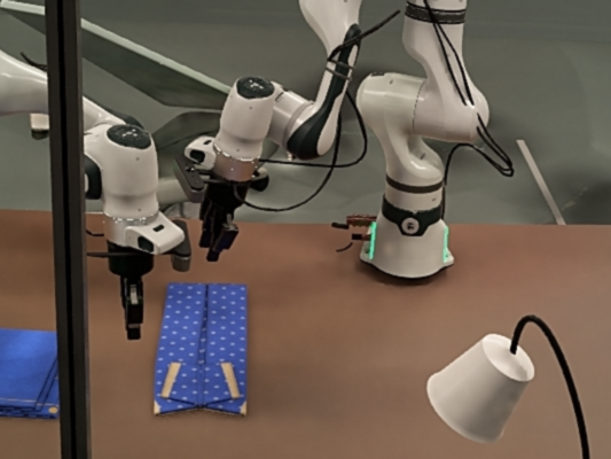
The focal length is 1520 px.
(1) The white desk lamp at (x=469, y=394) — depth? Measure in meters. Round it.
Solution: 2.1 m
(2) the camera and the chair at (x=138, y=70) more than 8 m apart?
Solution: No
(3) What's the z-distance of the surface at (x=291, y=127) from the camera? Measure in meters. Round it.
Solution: 2.7 m
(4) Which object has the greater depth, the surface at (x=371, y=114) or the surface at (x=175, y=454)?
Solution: The surface at (x=371, y=114)
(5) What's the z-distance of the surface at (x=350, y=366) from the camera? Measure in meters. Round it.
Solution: 2.8 m
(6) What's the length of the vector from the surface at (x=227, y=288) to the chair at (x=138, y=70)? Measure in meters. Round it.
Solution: 1.1 m
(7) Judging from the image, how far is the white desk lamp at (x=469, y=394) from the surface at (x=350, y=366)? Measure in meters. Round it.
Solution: 0.6 m
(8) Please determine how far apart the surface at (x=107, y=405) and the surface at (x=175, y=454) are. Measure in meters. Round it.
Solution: 0.2 m
